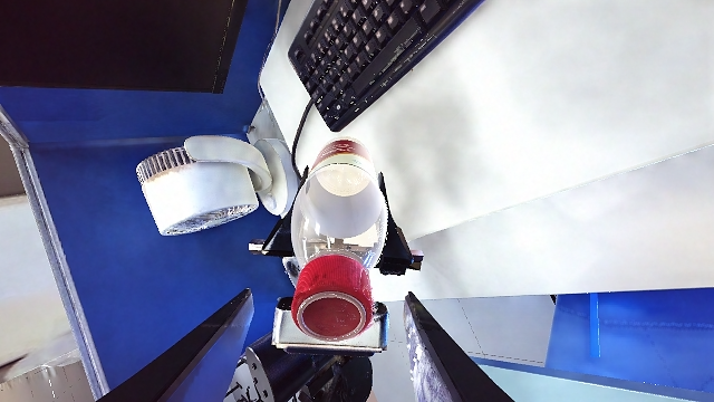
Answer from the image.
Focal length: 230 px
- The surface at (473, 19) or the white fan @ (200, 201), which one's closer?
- the surface at (473, 19)
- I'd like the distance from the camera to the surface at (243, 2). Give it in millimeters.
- 249 millimeters
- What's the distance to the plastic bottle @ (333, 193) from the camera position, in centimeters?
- 12.6 centimeters
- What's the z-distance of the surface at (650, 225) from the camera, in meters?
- 0.223 meters
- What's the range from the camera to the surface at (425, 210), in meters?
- 0.320 meters
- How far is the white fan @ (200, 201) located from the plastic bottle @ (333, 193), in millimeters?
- 420 millimeters
